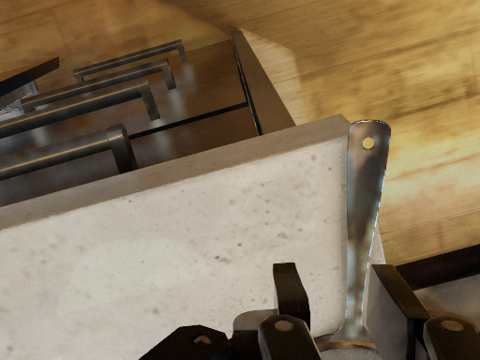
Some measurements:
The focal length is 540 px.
**State the up/down offset of the small round strainer at (x=365, y=195) from the gripper's pointing line in the gripper frame. I need it in millimeters.**
Up by 15 mm

**What distance lies between the point at (x=226, y=323) and the tips of the gripper, in millimeters?**
93 mm

**Straight-line distance, gripper fingertips to the point at (x=286, y=249), in millimeters?**
70 mm

**How much approach distance remains between the fingertips and the small round strainer at (x=365, y=195), in millimeters?**
62 mm

**How far do I shift left or right to line up with the small round strainer at (x=365, y=195), in millimeters?**
Right by 24 mm

**How far off is the point at (x=325, y=272) from the hand's fingertips, in millimeters?**
74 mm

